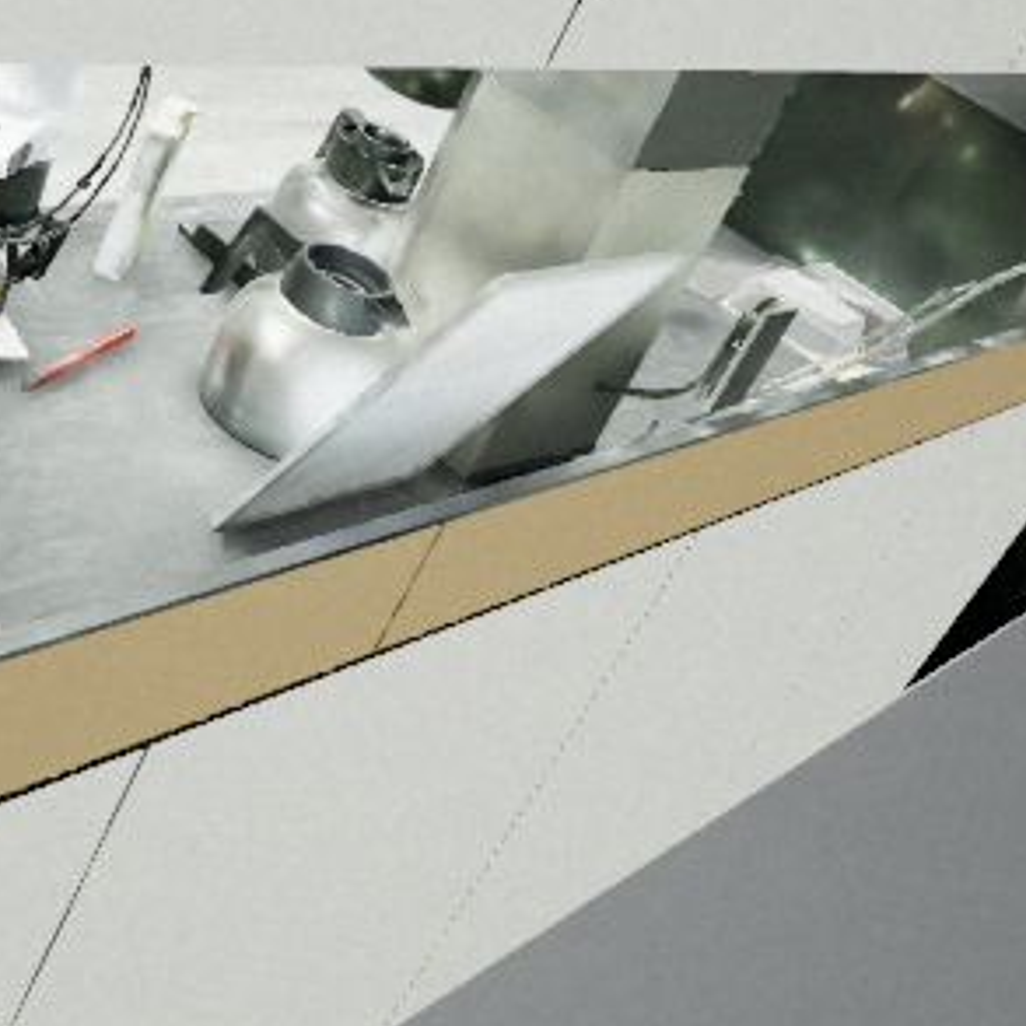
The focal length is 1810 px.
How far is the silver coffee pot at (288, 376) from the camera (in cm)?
163.1
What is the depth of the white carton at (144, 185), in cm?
176.3
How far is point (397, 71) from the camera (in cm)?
175.0
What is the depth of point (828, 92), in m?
2.522
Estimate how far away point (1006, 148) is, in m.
2.375
